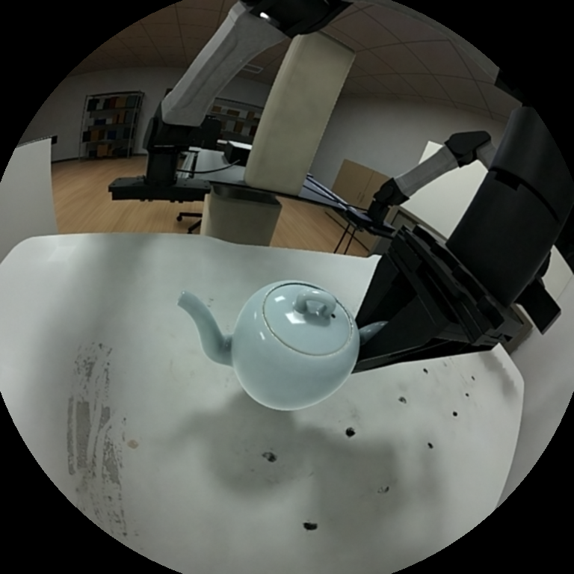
| depth at the pale blue porcelain teapot near x=247, y=348 | 9 cm. |
| the spot at x=422, y=194 to the spot at x=176, y=471 depth separation | 132 cm. |
| the spot at x=382, y=495 or the spot at x=441, y=466 nearer camera | The spot at x=382, y=495. |
| Euclidean the spot at x=495, y=288–the pale blue porcelain teapot near x=247, y=348 | 12 cm. |
| the spot at x=79, y=374 distance from viewpoint | 10 cm. |
| measured distance the spot at x=176, y=471 to the spot at x=422, y=194 | 201 cm. |
| the pale blue teaware near x=309, y=321 depth from viewpoint | 9 cm. |
| distance from camera to the spot at x=60, y=279 | 15 cm. |
